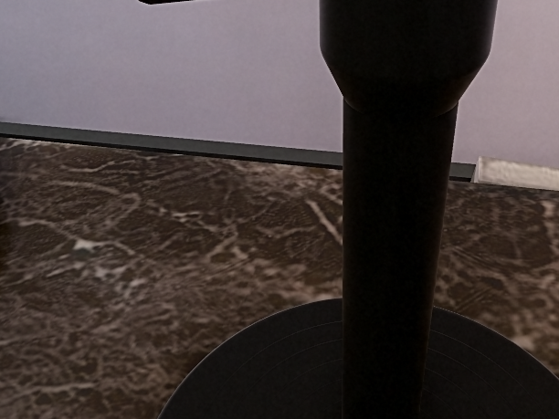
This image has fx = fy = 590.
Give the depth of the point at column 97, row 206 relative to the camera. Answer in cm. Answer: The estimated depth of the point at column 97, row 206 from the camera is 25.2cm.
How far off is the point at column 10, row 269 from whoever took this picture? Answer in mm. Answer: The point at column 10, row 269 lies at roughly 224mm from the camera.
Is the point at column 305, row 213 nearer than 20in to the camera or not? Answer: yes
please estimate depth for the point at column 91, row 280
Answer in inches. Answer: In this image, the depth of the point at column 91, row 280 is roughly 8.5in.
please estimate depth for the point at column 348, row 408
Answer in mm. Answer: The estimated depth of the point at column 348, row 408 from the camera is 117mm.
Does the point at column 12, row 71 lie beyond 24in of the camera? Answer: no
